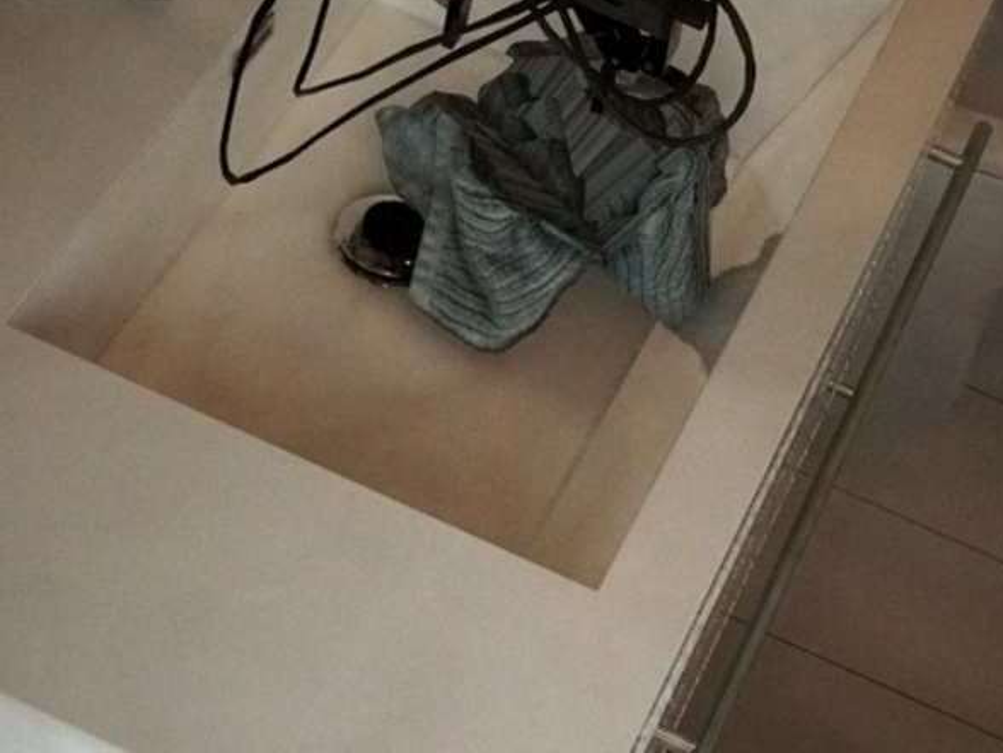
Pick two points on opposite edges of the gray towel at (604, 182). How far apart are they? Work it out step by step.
Actual size ≈ 18.7 cm
Edge pixels: (417, 211), (724, 164)
Apparent size = √((724 − 417)² + (211 − 164)²) = 311 px
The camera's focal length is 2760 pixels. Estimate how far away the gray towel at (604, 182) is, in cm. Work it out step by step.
Distance from the camera = focal length × actual size ÷ apparent size = 2760 × 18.7 ÷ 311 = 166.0 cm
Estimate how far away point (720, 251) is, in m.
1.66
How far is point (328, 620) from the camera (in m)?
1.32
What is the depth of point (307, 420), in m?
1.56
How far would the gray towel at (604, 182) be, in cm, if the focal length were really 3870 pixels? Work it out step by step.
Distance from the camera = focal length × actual size ÷ apparent size = 3870 × 18.7 ÷ 311 = 232.7 cm
